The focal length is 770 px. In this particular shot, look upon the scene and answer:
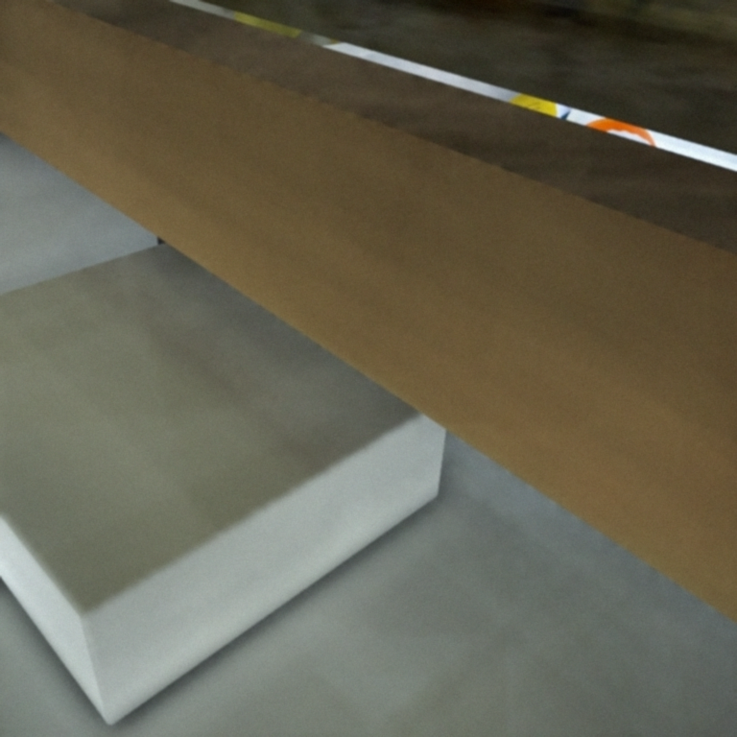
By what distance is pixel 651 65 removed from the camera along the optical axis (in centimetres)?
10.1

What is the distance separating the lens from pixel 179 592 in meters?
0.112

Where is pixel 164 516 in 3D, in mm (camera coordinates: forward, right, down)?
(115, -30, 22)

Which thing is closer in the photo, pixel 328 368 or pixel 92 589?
pixel 92 589

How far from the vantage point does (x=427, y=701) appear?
0.121 m

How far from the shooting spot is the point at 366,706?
0.393 feet

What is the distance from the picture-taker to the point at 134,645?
0.361 ft

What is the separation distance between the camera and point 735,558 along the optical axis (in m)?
0.066

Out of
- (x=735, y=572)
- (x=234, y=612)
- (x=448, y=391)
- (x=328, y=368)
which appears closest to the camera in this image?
(x=735, y=572)

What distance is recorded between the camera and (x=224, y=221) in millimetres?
111

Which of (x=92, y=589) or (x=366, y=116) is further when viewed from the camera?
(x=92, y=589)

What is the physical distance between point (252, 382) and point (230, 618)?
43 mm

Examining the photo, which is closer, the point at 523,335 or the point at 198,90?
the point at 523,335

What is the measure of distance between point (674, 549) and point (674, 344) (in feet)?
0.067

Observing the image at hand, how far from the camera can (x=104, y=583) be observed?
104 millimetres

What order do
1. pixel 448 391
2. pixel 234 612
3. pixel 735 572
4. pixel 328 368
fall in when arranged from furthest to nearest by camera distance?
pixel 328 368 > pixel 234 612 > pixel 448 391 > pixel 735 572

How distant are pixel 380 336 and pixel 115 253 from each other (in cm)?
15.5

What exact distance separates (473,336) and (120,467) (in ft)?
0.227

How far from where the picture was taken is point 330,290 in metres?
0.097

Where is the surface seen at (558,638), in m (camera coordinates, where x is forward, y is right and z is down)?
(0.132, 0.033, 0.046)

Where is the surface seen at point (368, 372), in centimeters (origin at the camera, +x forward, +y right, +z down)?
(9.7, 0.0, 0.1)

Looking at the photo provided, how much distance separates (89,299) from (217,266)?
6.2cm
